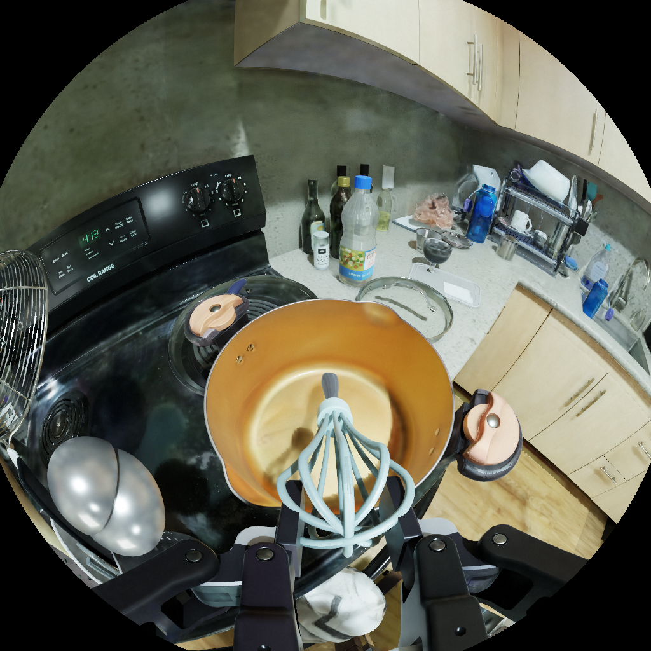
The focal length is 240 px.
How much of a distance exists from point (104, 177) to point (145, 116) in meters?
0.16

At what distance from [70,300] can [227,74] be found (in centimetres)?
59.8

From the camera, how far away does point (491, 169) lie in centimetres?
87.6

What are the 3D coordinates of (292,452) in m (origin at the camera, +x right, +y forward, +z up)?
(-0.040, 0.270, -0.157)

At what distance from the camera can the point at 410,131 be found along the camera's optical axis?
0.76 m

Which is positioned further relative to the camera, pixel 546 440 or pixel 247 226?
pixel 546 440

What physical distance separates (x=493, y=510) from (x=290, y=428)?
1.32m

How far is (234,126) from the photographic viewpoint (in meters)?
0.42

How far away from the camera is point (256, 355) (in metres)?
0.28

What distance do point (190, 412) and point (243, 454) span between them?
130 mm

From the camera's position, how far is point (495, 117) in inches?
22.66

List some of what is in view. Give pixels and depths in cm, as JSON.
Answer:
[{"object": "whisk", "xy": [330, 419], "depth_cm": 15.5}, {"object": "cabinet door", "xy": [540, 401], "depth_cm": 78.9}, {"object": "clear cooking oil bottle", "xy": [358, 205], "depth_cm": 47.8}, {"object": "ladle", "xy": [98, 476], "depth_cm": 6.4}]

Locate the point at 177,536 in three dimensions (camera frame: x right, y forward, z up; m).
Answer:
(-0.157, 0.154, -0.224)

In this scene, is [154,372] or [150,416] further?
[154,372]

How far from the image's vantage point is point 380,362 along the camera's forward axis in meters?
0.32

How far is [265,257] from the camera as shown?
58.6 cm

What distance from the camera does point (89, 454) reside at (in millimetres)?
69
